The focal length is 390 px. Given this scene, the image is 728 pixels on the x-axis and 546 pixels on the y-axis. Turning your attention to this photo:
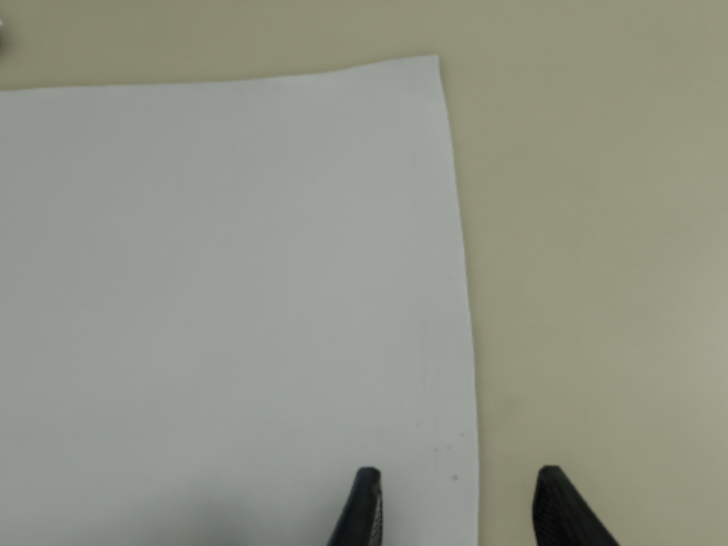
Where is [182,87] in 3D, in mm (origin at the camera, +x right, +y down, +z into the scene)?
(-125, -132, 296)

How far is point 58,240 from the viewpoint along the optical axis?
0.844 feet

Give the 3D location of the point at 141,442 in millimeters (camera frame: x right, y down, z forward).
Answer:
(-102, 79, 198)

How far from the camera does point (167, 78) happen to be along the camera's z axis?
0.310m

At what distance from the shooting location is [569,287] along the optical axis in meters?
0.193

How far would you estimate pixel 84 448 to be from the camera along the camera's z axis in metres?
0.202

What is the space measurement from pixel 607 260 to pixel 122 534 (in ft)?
0.858

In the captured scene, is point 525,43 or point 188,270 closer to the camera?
point 188,270

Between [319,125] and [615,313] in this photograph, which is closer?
[615,313]

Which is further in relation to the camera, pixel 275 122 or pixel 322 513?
pixel 275 122

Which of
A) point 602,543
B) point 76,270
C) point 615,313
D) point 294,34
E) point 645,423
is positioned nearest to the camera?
point 602,543

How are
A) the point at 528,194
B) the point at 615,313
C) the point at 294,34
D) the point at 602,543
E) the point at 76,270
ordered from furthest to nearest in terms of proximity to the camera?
the point at 294,34 → the point at 76,270 → the point at 528,194 → the point at 615,313 → the point at 602,543

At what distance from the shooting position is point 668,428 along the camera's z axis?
160mm

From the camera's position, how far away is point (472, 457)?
16.7 centimetres

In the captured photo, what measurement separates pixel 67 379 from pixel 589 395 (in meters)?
0.257

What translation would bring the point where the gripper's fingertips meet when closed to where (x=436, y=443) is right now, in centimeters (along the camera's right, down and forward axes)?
(0.3, 1.0, 5.5)

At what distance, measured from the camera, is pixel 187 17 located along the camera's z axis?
33.8cm

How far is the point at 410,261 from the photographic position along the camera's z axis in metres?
0.213

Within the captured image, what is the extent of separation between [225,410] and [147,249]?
10.9 centimetres

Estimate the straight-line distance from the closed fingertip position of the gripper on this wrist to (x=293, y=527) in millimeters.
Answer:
89

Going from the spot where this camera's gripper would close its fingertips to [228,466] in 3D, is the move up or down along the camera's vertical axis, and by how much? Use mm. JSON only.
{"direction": "down", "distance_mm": 20}

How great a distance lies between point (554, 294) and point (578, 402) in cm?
5.4

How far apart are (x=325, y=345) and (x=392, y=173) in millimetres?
110

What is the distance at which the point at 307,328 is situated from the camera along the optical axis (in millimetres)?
207

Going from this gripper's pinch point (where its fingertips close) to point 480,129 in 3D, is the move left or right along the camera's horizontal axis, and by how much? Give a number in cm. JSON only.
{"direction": "right", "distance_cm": 4.6}

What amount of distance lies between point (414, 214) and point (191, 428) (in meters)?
0.156

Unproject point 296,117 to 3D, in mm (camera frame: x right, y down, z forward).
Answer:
(-43, -104, 270)
